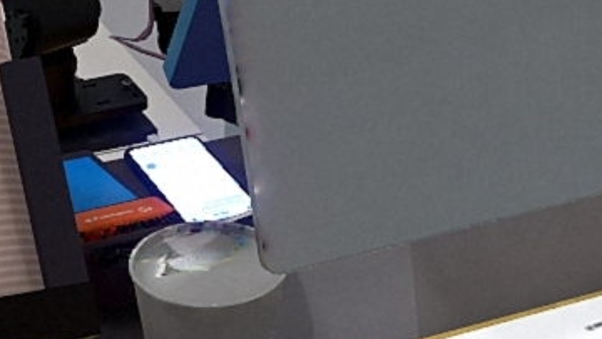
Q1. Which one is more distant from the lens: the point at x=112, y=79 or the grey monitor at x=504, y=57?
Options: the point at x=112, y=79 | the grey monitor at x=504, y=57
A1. the point at x=112, y=79

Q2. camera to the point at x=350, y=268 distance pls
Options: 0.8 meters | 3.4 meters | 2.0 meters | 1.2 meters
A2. 1.2 meters

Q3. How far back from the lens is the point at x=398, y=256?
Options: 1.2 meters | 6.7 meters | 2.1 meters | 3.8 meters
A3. 1.2 meters

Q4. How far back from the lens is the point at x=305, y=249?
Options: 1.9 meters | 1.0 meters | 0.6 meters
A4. 1.0 meters

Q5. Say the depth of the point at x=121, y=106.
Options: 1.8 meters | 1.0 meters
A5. 1.8 meters

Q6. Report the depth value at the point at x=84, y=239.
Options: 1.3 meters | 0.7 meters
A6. 1.3 meters

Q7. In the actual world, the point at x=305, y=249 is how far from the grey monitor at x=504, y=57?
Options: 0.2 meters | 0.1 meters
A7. 0.2 meters

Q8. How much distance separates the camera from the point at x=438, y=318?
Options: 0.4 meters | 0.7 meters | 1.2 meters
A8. 1.2 meters

